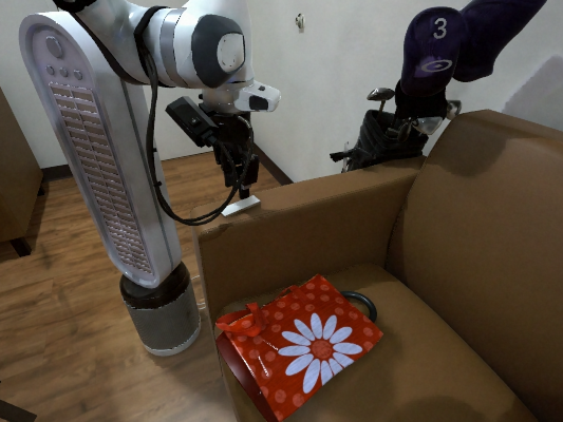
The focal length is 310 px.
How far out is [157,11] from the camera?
1.297 ft

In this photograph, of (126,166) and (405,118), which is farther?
(405,118)

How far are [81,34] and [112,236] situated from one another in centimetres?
54.3

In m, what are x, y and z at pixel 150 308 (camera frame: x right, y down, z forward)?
(-0.407, 0.304, 0.969)

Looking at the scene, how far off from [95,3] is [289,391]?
623 millimetres

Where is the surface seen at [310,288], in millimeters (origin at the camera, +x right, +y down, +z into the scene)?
(67, 182, 734)

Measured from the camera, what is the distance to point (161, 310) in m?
0.986

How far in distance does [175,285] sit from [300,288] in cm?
46.4

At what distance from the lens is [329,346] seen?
0.608 m

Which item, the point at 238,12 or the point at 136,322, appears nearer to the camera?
the point at 238,12

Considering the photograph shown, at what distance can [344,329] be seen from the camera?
64.2 cm

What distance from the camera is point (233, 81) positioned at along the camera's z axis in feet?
1.603

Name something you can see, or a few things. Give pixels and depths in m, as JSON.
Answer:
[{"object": "black lock", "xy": [360, 296], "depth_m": 0.762}, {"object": "silver rectangular bar", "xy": [249, 203], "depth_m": 0.678}, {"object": "red bag", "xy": [294, 329], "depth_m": 0.638}, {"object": "golf club", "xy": [436, 43], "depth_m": 0.557}]

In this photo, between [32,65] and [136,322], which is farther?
[136,322]

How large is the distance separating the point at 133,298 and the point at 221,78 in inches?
30.81

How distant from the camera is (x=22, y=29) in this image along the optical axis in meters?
0.586

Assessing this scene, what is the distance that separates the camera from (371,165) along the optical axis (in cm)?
86.4

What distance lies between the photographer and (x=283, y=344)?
609 mm
